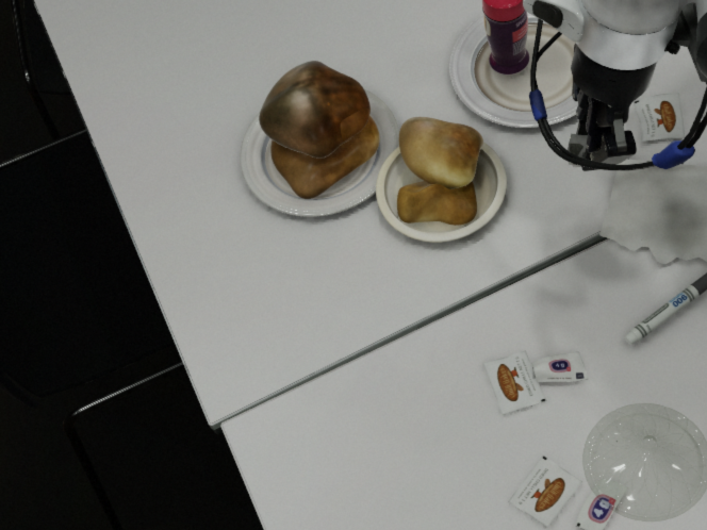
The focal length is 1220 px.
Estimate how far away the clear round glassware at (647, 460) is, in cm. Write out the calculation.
True size ≈ 12.2 cm
Endpoints: (647, 403), (647, 521)
Size in the image = 521 − 403 = 118 px
Distance = focal length × true size ÷ size in the image = 1220 × 12.2 ÷ 118 = 126.1 cm
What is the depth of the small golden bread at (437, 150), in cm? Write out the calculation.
True size ≈ 7.1 cm
Endpoints: (429, 183), (445, 121)
Size in the image = √((445 − 429)² + (183 − 121)²) = 64 px
Distance = focal length × true size ÷ size in the image = 1220 × 7.1 ÷ 64 = 135.3 cm
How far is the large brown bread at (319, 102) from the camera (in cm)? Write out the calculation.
True size ≈ 10.5 cm
Endpoints: (295, 151), (336, 71)
Size in the image = √((336 − 295)² + (151 − 71)²) = 90 px
Distance = focal length × true size ÷ size in the image = 1220 × 10.5 ÷ 90 = 142.3 cm
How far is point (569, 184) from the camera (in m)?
1.367
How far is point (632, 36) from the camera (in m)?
1.012
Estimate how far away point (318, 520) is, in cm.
121.8
